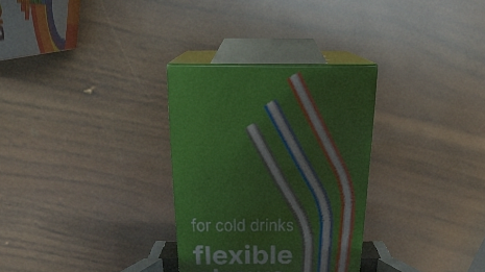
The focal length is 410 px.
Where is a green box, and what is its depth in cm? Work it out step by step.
Pixel: (274, 172)
Edges: (171, 162), (370, 162)
Size in pixels = 370 − 171 = 199 px
True size ≈ 7.6 cm
Depth = focal length × true size ÷ size in pixels = 410 × 7.6 ÷ 199 = 15.7 cm
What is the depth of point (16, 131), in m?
0.222
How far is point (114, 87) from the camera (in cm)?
21.4
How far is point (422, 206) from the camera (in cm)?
23.8
